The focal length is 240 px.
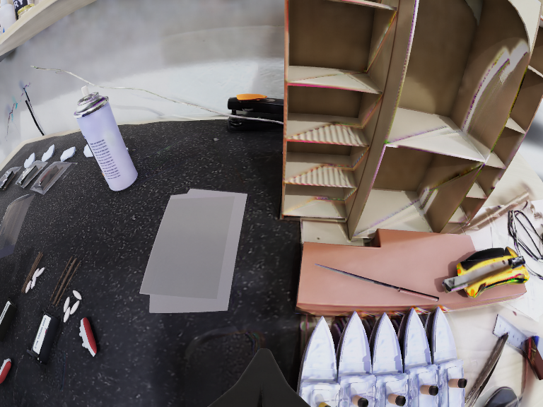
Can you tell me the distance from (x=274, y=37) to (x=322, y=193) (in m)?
0.32

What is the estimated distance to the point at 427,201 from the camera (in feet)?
0.91

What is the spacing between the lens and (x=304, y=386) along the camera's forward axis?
0.457 feet

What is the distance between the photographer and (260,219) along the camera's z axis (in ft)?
0.95

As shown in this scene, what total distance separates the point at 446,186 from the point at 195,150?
0.38 meters

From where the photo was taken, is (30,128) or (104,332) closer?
(104,332)

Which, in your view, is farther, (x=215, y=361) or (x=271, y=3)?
(x=271, y=3)

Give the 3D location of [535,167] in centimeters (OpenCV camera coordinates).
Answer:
(97.0, -13.1, 49.3)

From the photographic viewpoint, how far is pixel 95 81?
0.44 metres

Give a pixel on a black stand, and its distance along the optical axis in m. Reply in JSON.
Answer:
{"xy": [43, 331], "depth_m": 0.166}

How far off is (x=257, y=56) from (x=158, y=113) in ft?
0.92

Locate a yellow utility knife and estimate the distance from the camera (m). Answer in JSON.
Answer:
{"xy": [479, 273], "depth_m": 0.179}

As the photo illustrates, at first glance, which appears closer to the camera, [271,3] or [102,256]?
[102,256]

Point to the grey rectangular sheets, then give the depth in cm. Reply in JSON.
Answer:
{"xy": [196, 260], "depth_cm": 24.8}

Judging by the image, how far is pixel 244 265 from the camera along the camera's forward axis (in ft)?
0.82

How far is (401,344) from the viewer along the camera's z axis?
0.17 meters

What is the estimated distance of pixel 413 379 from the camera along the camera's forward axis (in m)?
0.14

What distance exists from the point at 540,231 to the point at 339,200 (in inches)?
17.31

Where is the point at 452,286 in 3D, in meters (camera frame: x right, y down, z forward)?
(0.174, 0.080, 0.177)

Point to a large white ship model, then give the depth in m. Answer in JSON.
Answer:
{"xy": [392, 396], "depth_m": 0.122}

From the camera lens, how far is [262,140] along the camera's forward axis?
41.0cm
